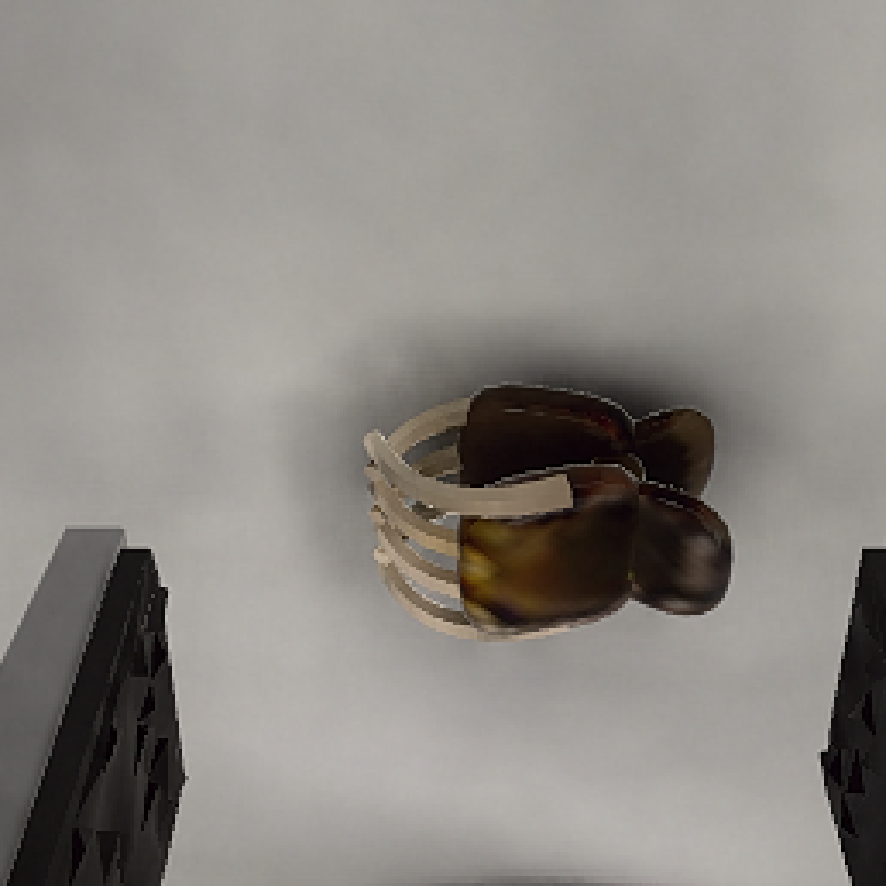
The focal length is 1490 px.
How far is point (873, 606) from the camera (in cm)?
9.7
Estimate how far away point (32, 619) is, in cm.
9.3
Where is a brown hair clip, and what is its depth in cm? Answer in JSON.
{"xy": [527, 479], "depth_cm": 10.8}
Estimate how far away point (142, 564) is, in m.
0.098
